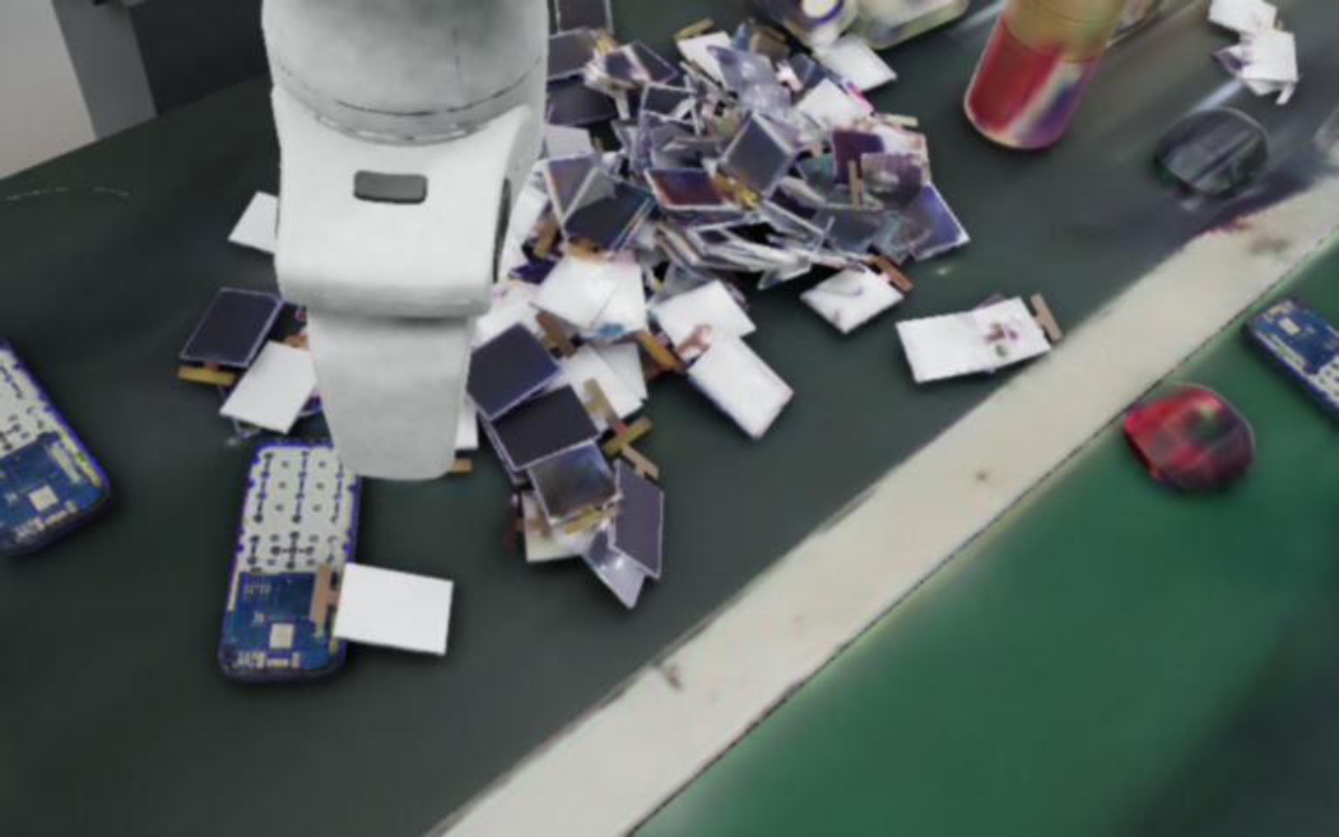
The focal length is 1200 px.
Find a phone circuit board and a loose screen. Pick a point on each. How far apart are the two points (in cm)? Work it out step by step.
Phone circuit board: pixel (1317, 367), depth ≈ 66.2 cm
Loose screen: pixel (516, 379), depth ≈ 56.8 cm
Offset in the image plane ≈ 43.0 cm
Depth offset = 66.2 − 56.8 = 9.4 cm
Total distance = √(offset in the image plane² + depth offset²) = √(43.0² + 9.4²) = 44.0 cm
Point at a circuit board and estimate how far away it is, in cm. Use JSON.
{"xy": [272, 583], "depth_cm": 50.3}
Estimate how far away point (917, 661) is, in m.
0.536
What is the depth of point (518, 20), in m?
0.356
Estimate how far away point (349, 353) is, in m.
0.371
